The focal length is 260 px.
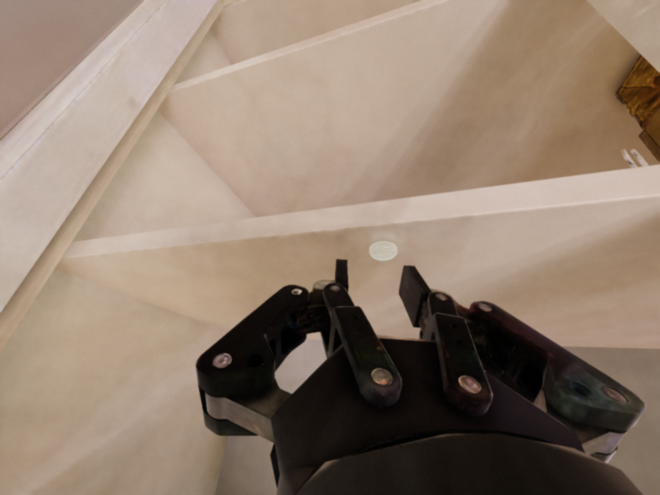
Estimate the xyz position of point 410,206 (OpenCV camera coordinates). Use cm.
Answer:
(5.1, -2.6, 16.2)

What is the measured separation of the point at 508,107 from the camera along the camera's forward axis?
0.37m

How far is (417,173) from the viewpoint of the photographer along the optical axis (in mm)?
492

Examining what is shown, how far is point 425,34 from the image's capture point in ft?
1.00

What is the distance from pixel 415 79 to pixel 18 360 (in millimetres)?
549

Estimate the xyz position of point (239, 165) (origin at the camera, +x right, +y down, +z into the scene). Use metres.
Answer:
(-0.180, -0.162, 0.511)

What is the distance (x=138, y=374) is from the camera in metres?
0.35

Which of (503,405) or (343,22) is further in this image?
(343,22)

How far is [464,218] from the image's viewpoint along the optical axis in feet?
0.49

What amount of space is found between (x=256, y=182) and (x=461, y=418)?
1.799 ft

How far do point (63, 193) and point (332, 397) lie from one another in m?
0.31

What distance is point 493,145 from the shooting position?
429 mm

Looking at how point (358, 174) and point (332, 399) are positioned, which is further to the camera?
point (358, 174)

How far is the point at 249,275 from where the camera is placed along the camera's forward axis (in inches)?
10.00

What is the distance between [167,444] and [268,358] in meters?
0.46

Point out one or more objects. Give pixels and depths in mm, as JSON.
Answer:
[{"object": "translucent oval disc", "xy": [384, 247], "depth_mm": 174}]

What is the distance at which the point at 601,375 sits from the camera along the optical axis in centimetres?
8.5

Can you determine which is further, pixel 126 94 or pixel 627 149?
pixel 627 149
